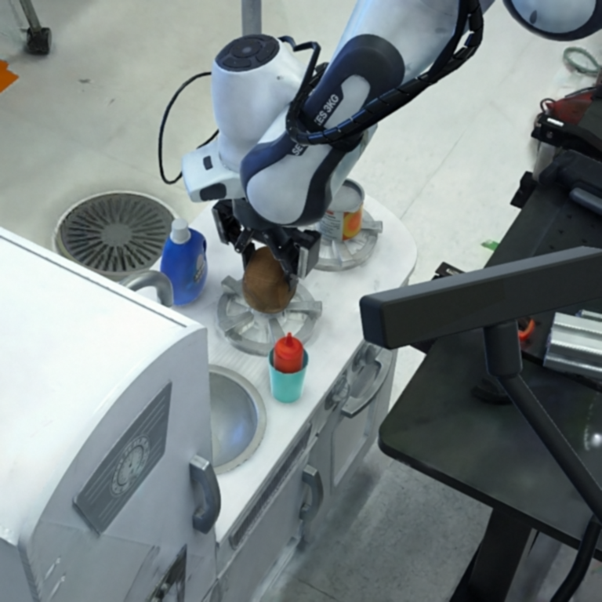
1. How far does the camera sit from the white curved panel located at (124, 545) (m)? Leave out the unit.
1.08
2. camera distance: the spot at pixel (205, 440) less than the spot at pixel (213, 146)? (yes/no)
Yes.
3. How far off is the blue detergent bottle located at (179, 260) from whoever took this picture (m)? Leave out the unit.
1.49
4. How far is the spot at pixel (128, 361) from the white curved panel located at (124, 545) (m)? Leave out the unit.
0.18
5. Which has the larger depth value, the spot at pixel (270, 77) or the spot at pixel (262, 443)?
spot at pixel (262, 443)
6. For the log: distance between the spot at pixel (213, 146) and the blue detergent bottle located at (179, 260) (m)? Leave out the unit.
0.20
